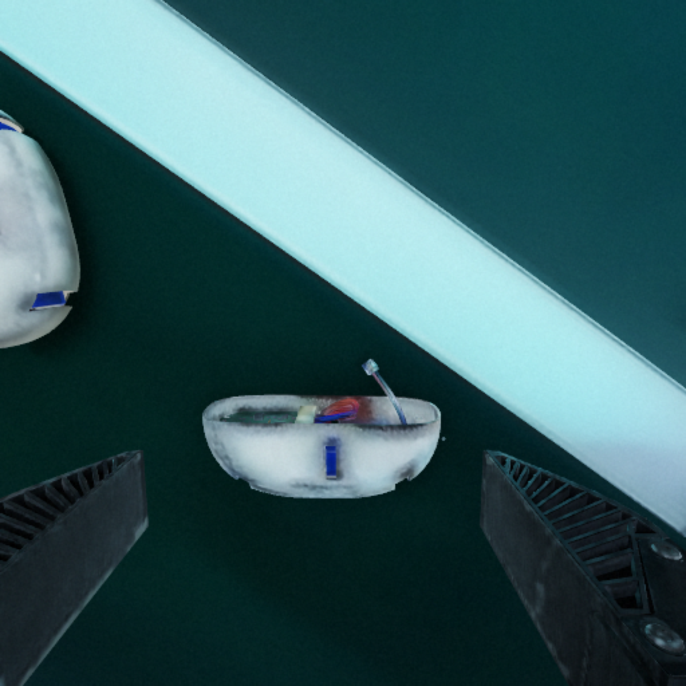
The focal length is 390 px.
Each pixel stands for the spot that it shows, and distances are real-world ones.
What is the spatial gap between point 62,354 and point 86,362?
0.037ft

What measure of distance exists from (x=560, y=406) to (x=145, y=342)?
0.190m

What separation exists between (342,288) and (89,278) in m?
0.111

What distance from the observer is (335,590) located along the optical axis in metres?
0.193

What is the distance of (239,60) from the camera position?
15.8 centimetres

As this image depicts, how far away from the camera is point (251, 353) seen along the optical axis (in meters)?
0.175

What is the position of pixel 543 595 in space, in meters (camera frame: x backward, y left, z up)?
(-0.086, -0.044, -0.056)

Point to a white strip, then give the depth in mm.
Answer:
(566, 385), 176 mm

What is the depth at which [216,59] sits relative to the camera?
0.519ft

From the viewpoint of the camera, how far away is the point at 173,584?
0.637ft

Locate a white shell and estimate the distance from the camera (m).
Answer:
[291, 430], 0.149 m

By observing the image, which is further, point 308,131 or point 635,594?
point 308,131

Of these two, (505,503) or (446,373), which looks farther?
(446,373)

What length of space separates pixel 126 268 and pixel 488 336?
0.162m

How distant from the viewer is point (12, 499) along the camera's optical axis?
9.6cm

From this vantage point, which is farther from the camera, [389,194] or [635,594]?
[389,194]

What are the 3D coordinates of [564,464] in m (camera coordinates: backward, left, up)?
(-0.180, -0.103, -0.056)

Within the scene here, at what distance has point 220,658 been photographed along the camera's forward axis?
0.200 m

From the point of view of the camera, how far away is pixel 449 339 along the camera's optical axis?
0.174m
